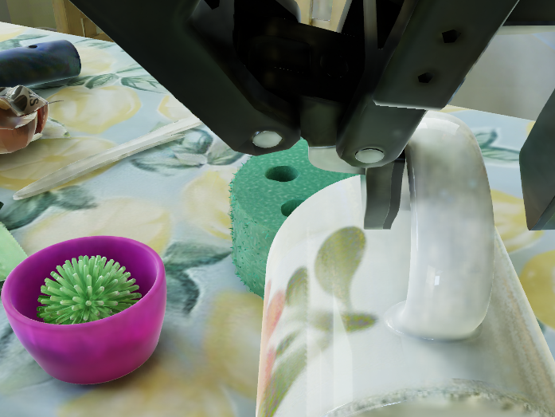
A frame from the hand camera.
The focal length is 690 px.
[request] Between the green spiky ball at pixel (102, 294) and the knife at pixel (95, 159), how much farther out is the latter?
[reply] 6.0 in
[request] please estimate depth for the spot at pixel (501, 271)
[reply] 7.4 in
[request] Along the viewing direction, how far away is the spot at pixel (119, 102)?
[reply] 19.5 in
